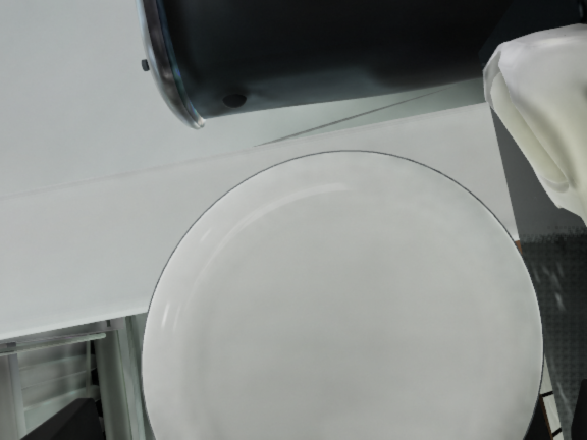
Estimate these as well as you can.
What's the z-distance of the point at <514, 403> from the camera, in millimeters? The point at <514, 403> sits about 101 millimeters away.
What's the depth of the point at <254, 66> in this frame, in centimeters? Close to 128.3 centimeters.
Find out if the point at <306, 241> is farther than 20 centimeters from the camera No.
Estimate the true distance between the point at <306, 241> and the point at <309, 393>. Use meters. The distance is about 0.026 meters.
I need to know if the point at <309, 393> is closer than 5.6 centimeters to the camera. No.
